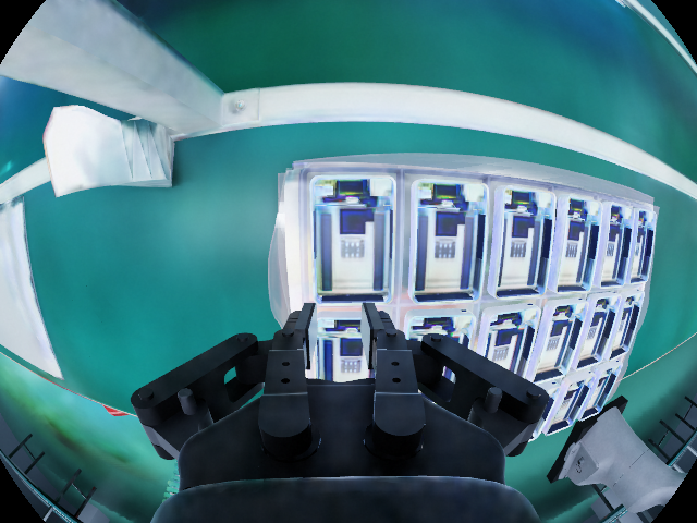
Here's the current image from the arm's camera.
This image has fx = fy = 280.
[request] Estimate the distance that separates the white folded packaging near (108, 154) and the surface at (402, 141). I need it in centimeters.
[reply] 27.5 cm.
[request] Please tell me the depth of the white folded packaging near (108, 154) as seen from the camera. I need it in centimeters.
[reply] 16.3 cm.
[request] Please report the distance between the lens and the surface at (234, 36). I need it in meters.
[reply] 0.224 m.
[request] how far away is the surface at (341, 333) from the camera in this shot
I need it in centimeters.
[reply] 25.3 cm.
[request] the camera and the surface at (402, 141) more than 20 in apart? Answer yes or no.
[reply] No.
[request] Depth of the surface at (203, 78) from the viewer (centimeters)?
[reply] 17.7 cm.
